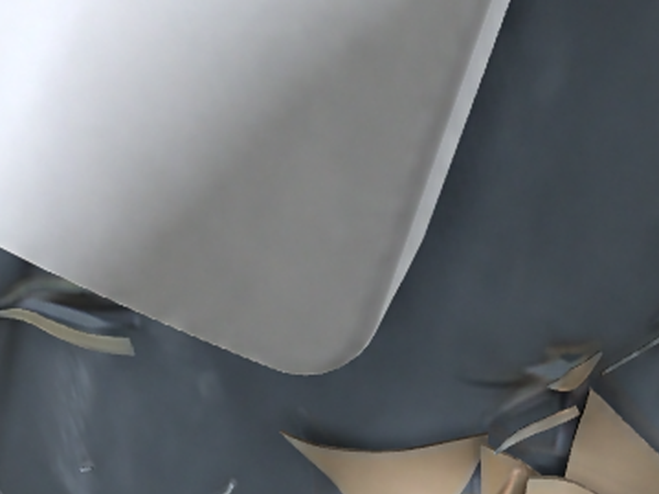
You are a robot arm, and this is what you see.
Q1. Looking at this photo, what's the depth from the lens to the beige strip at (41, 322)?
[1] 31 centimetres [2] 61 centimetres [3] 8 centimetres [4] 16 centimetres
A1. 4

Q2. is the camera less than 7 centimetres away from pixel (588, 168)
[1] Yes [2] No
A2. 2

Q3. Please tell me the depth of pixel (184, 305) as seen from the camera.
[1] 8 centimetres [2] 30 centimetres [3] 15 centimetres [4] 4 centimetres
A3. 1

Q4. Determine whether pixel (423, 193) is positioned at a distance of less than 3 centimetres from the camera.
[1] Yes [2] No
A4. 2

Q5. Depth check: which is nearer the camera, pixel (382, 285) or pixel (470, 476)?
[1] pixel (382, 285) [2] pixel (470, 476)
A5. 1

